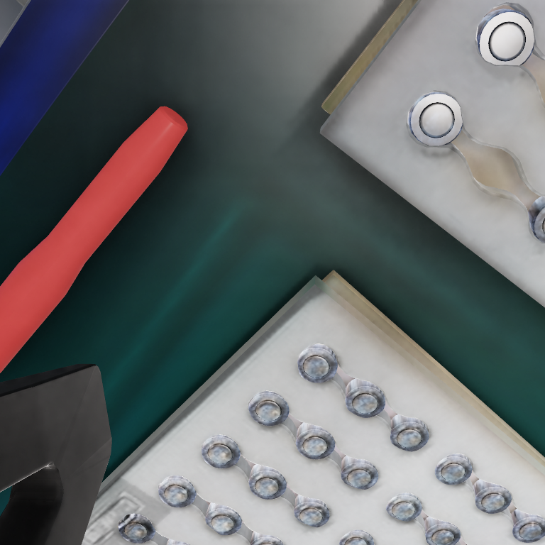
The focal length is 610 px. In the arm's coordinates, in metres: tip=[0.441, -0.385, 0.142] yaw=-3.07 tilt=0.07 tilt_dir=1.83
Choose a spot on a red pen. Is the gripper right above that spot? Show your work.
Red pen: pixel (33, 285)
Spot straight below the gripper: (384, 199)
Error right in the image ≈ -0.094 m
Error up in the image ≈ -0.018 m
Image right, in the arm's axes = (cos(yaw), sin(yaw)) = (cos(-3.07), sin(-3.07)) = (-0.997, -0.072)
Image up, in the arm's axes = (-sin(yaw), cos(yaw)) = (0.072, -0.997)
Move = error right × image right + error up × image up = -0.094 × (-0.997, -0.072) + (-0.018) × (0.072, -0.997) = (0.092, 0.025) m
Goal = tip + move = (0.441, -0.385) + (0.092, 0.025) = (0.533, -0.360) m
Distance to move = √(0.092² + 0.025²) = 0.095 m
Lined up (within 0.02 m)? 0.095 ≥ 0.02, so no
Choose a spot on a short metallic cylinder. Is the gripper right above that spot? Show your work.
Short metallic cylinder: pixel (439, 113)
Spot straight below the gripper: (384, 199)
Error right in the image ≈ 0.010 m
Error up in the image ≈ 0.028 m
Image right, in the arm's axes = (cos(yaw), sin(yaw)) = (cos(-3.07), sin(-3.07)) = (-0.997, -0.072)
Image up, in the arm's axes = (-sin(yaw), cos(yaw)) = (0.072, -0.997)
Move = error right × image right + error up × image up = 0.010 × (-0.997, -0.072) + 0.028 × (0.072, -0.997) = (-0.008, -0.029) m
Goal = tip + move = (0.441, -0.385) + (-0.008, -0.029) = (0.433, -0.414) m
Distance to move = √((-0.008)² + (-0.029)²) = 0.030 m
Lined up (within 0.02 m)? 0.030 ≥ 0.02, so no
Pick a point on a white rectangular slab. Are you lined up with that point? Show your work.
White rectangular slab: pixel (334, 311)
Spot straight below the gripper: (384, 199)
Error right in the image ≈ -0.014 m
Error up in the image ≈ -0.029 m
Image right, in the arm's axes = (cos(yaw), sin(yaw)) = (cos(-3.07), sin(-3.07)) = (-0.997, -0.072)
Image up, in the arm's axes = (-sin(yaw), cos(yaw)) = (0.072, -0.997)
Move = error right × image right + error up × image up = -0.014 × (-0.997, -0.072) + (-0.029) × (0.072, -0.997) = (0.012, 0.030) m
Goal = tip + move = (0.441, -0.385) + (0.012, 0.030) = (0.453, -0.355) m
Distance to move = √(0.012² + 0.030²) = 0.032 m
Lined up (within 0.02 m)? 0.032 ≥ 0.02, so no
